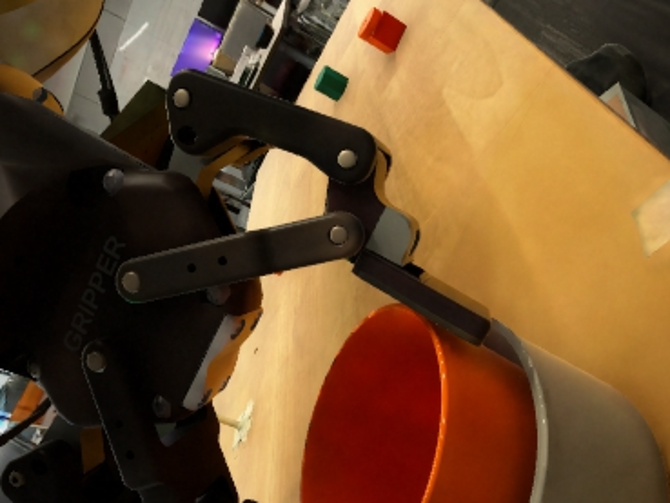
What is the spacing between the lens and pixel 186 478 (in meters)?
0.147

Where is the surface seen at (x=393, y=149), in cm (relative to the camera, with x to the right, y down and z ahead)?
(5.5, -9.5, 45.6)

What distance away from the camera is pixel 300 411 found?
1.366ft

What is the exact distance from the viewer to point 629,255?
18.3 centimetres

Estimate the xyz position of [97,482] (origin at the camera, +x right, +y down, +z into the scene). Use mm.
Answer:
(-79, 77, 172)

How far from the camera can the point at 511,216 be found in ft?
0.849

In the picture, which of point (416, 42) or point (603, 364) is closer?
point (603, 364)

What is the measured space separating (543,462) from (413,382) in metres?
0.069

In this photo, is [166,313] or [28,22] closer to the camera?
[166,313]

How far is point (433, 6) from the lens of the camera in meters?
0.511

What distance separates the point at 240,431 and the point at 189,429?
0.398m

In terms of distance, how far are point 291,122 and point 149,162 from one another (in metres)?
0.124

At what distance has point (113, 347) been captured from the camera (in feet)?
0.463

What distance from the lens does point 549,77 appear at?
0.903ft

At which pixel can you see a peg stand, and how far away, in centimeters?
(242,429), 52.8 centimeters

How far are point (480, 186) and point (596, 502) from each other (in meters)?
0.206

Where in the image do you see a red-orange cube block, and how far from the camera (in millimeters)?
(382,35), 561 millimeters

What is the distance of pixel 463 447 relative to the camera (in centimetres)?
11.0

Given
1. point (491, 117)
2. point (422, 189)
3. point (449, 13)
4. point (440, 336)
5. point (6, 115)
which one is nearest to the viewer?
point (440, 336)

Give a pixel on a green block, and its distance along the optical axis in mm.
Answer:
(327, 77), 711 mm
